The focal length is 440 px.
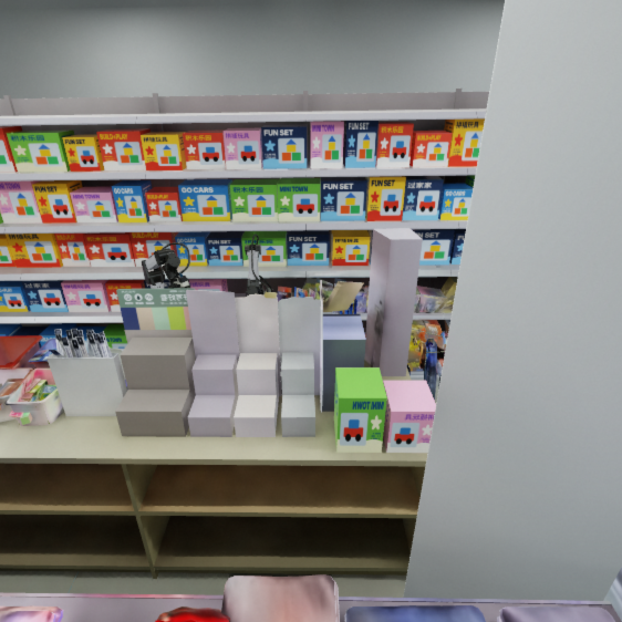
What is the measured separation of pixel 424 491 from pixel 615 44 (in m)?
1.05

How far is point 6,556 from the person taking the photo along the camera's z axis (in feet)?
6.47

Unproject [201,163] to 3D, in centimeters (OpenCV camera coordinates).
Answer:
(-68.4, -92.4, 272.2)

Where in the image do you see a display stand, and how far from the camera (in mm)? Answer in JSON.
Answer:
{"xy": [300, 359], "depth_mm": 1818}

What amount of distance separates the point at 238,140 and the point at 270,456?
190.7 centimetres

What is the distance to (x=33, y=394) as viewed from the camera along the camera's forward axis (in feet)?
6.03

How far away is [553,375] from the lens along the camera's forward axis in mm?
896

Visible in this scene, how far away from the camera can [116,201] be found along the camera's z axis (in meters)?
2.81

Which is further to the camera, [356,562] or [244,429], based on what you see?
[356,562]

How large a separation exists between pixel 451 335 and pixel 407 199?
2.02 m

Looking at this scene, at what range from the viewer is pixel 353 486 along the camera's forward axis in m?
1.91

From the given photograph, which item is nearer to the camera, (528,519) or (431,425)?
(528,519)

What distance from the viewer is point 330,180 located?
109.20 inches

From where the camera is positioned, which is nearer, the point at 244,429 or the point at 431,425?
the point at 431,425

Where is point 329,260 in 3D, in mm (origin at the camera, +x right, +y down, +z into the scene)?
(129, -365, 3167)

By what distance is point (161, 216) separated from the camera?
2856mm

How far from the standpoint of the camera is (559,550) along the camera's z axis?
1046 mm

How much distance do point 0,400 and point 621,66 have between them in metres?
2.17
